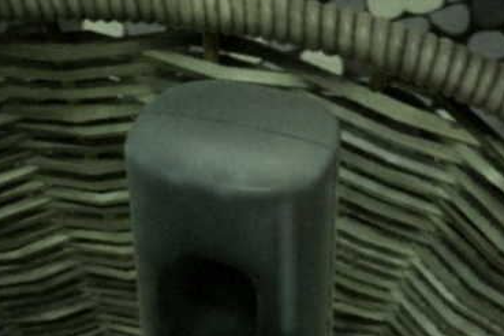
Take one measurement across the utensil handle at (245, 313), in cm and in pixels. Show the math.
Actual span: about 2.1 cm
Edges: (139, 313), (332, 313)
Span in pixels = 332 - 139 = 193 px
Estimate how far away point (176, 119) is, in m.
0.071
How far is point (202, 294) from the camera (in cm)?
8.3
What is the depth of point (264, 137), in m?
0.069
